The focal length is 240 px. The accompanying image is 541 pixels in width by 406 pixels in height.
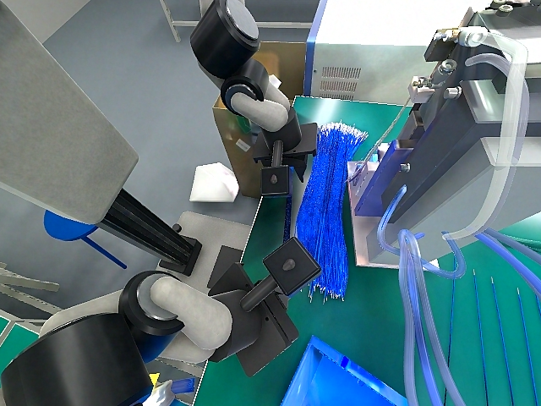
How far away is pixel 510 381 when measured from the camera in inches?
13.18

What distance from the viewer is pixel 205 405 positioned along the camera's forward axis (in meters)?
0.34

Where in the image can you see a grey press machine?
(493, 134)

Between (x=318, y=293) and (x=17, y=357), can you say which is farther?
(x=318, y=293)

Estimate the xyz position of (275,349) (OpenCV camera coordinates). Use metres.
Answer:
(0.004, 0.143, 0.231)

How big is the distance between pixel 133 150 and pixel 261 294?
392 millimetres

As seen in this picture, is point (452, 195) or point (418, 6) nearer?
point (452, 195)

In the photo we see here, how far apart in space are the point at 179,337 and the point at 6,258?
197.3cm

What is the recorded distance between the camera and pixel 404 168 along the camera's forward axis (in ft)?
0.83

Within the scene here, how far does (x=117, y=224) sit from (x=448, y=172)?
26.15 inches

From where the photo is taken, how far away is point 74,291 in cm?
123.9

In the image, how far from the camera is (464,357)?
1.149 ft

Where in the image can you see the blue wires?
(333,215)

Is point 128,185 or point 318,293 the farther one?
point 128,185

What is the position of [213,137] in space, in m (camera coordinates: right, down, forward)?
(-0.428, -0.478, 1.688)

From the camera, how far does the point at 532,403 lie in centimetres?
32.6

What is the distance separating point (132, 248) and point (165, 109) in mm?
1164

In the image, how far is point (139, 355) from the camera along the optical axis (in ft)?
0.48

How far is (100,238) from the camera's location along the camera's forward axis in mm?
1376
